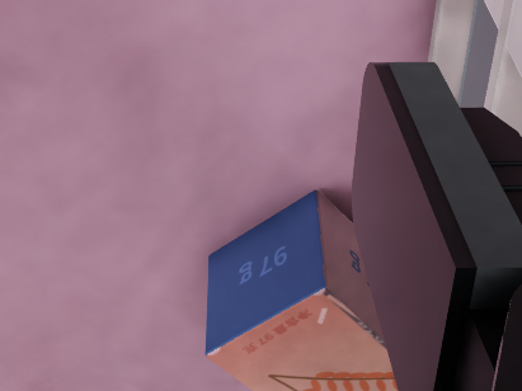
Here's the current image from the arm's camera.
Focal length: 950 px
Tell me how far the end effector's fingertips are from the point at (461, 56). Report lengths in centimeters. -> 22.0 cm away.
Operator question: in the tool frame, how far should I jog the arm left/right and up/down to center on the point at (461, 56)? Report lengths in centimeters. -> Shift 9.5 cm right and 8.0 cm down.
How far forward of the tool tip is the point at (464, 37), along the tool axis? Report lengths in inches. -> Approx. 7.1 in.
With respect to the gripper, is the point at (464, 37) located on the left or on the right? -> I'm going with right.
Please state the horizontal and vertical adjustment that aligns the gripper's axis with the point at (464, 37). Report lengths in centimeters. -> It's 9.5 cm right and 7.3 cm down.
